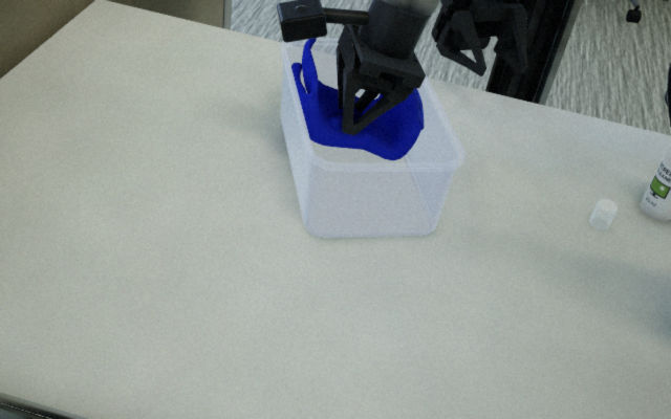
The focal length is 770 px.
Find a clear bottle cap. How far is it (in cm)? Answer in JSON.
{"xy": [602, 221], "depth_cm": 81.5}
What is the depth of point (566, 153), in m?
0.927
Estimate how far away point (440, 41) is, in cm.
98.2
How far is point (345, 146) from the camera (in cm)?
81.3
